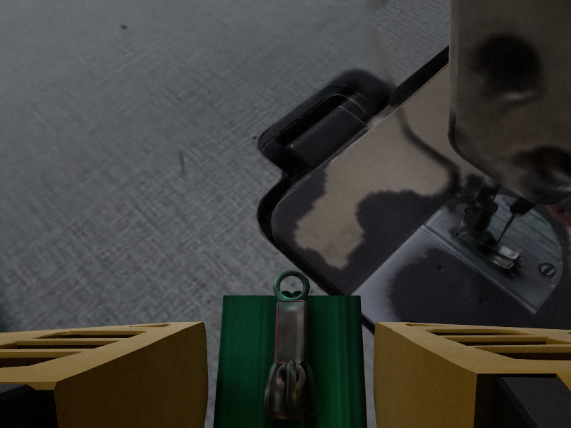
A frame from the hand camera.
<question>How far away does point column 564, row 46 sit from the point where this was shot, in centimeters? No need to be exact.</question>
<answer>14 cm</answer>
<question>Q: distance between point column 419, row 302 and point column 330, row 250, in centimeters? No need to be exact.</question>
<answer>5 cm</answer>
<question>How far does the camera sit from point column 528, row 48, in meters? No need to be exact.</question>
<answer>0.15 m</answer>
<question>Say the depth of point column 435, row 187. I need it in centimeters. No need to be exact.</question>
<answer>28 cm</answer>
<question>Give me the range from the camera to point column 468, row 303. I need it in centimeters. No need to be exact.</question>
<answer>25 cm</answer>
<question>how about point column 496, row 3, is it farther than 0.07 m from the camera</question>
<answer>yes</answer>
